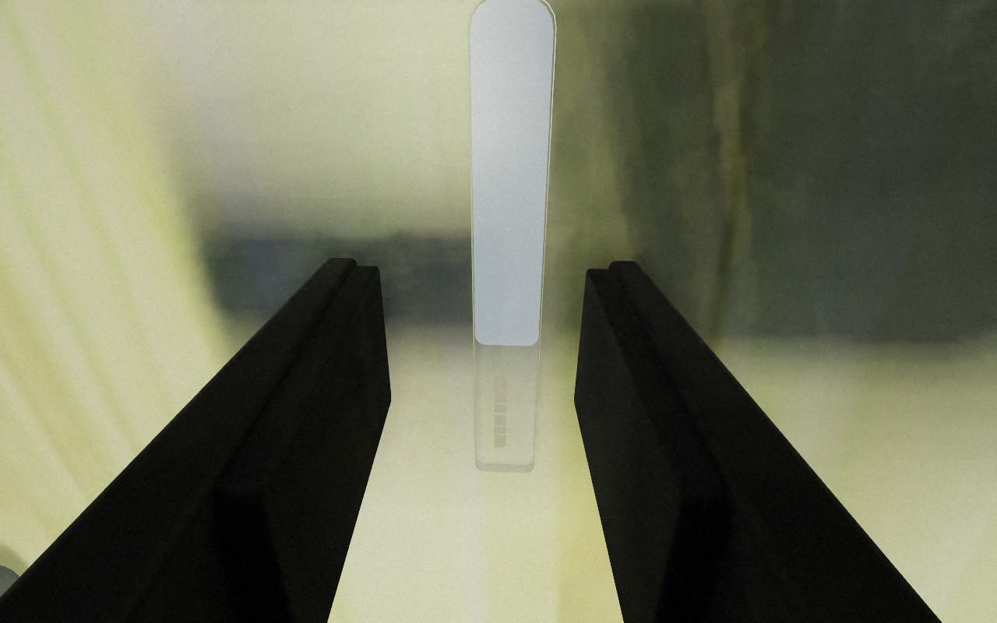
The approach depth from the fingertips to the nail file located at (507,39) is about 1.8 centimetres.
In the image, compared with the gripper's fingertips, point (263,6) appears higher.
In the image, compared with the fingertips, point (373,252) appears higher.
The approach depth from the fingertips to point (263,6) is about 2.3 centimetres.
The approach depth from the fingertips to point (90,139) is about 2.5 centimetres.
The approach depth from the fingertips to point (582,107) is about 2.1 centimetres.
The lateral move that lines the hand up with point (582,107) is 1.5 centimetres to the right.
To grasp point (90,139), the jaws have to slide left.
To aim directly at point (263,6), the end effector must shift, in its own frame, up.
